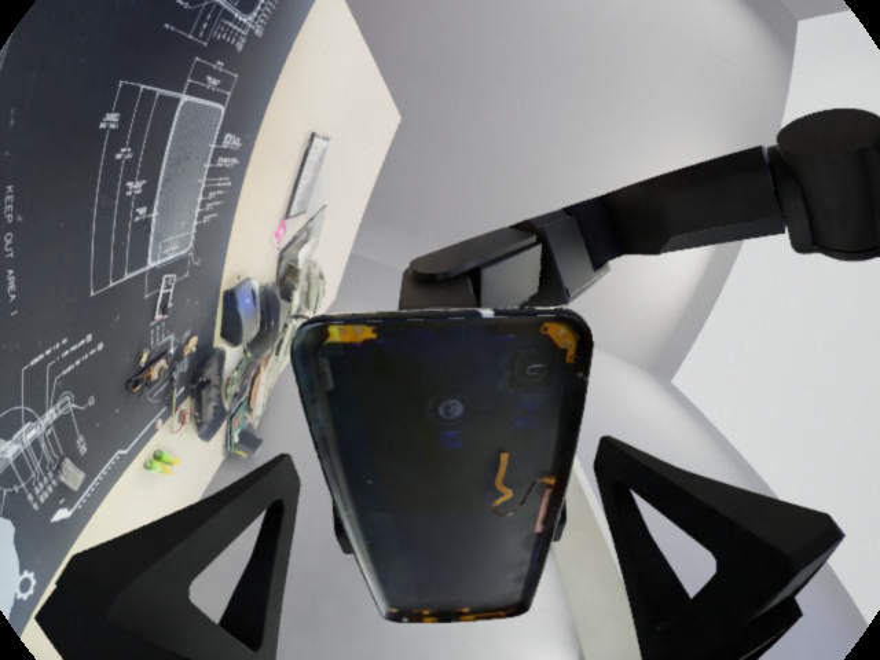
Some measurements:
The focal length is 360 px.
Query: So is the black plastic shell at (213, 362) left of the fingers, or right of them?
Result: Left.
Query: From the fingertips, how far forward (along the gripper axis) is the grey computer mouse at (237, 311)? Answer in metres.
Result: Roughly 0.190 metres.
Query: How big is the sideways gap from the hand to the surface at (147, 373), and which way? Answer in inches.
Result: Left 7.4 inches.
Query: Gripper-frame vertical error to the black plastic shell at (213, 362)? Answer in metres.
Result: Down 0.057 metres.
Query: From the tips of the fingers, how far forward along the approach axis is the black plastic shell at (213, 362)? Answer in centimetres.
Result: Roughly 17.3 centimetres.
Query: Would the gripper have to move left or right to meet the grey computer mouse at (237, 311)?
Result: Left.
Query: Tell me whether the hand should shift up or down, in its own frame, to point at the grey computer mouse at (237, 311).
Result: Down.
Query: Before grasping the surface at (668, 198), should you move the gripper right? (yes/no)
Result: Yes.
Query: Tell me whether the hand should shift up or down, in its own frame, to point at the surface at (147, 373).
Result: Down.
